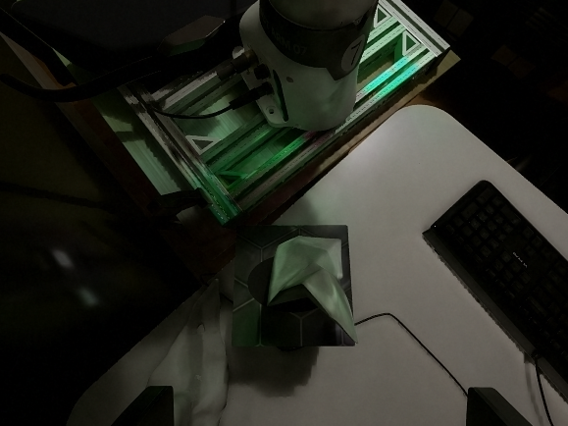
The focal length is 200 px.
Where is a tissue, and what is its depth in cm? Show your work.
Pixel: (307, 263)
Edges: (268, 284), (344, 290)
Apparent span = sqrt((344 - 268)^2 + (290 - 284)^2) = 76 px
True span ≈ 6.0 cm
Distance from the camera = focal length * true span / apparent span = 200 * 6.0 / 76 = 15.8 cm
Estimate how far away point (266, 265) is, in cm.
19.1
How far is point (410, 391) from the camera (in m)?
0.285
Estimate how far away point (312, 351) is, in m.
0.294
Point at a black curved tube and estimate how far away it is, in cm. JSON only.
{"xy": [66, 94], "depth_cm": 30.0}
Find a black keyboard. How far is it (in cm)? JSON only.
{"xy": [482, 258], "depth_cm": 30.3}
